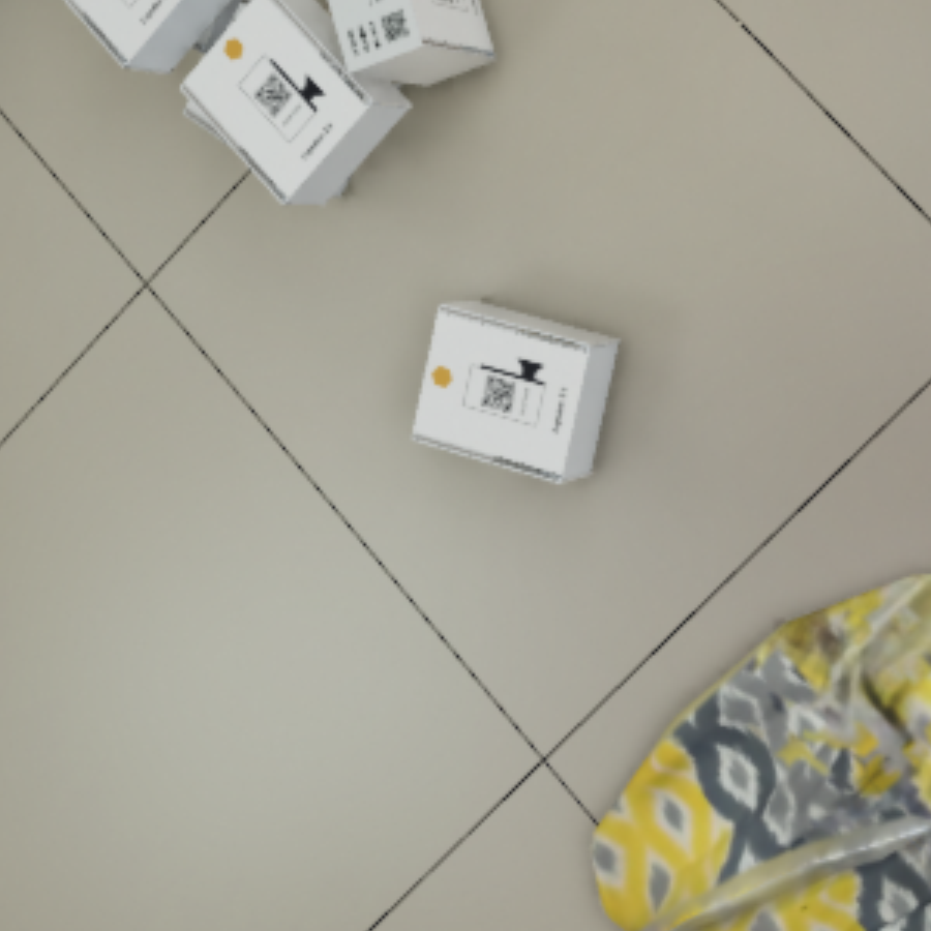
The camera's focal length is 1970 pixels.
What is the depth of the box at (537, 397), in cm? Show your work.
True size ≈ 16.0 cm
Edge pixels: (425, 369), (601, 413)
Size in the image = √((601 - 425)² + (413 - 369)²) = 181 px
Depth = focal length × true size / size in the image = 1970 × 16.0 / 181 = 174.1 cm
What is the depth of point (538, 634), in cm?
179.0
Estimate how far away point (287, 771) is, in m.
1.879
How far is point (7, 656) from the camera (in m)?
1.982
